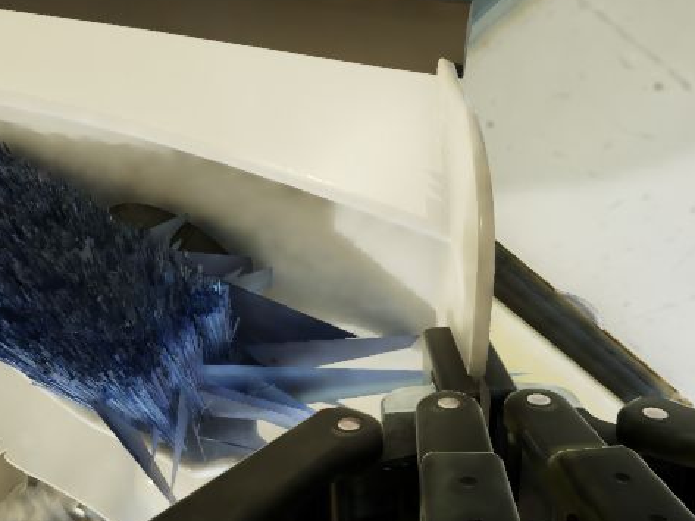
Please give distance of the spot at <673, 328> from the spot at <357, 332>.
A) 3.6 cm
B) 24.8 cm
C) 13.0 cm
D) 6.9 cm
Answer: B
nearer the camera? the spot at <225, 213> or the spot at <338, 116>
A) the spot at <338, 116>
B) the spot at <225, 213>
Answer: A
Between the spot at <628, 278> and the spot at <63, 270>, which is nearer the lens?
A) the spot at <63, 270>
B) the spot at <628, 278>
Answer: A
Note to self: check how much farther the spot at <673, 328> is from the camera than the spot at <357, 332>.
A) 9.9 cm
B) 17.1 cm
C) 29.5 cm
Answer: B
Please tell me the depth of the spot at <591, 394> as seen from the camera.
A) 60.3 cm
B) 40.5 cm
Answer: B
dist the spot at <225, 213> to the spot at <591, 394>?
A) 29.6 cm
B) 46.3 cm
Answer: A
Checking: how far is the spot at <63, 270> from the spot at <338, 116>?
A) 3.8 cm
B) 5.8 cm
C) 13.3 cm
D) 8.8 cm
Answer: D
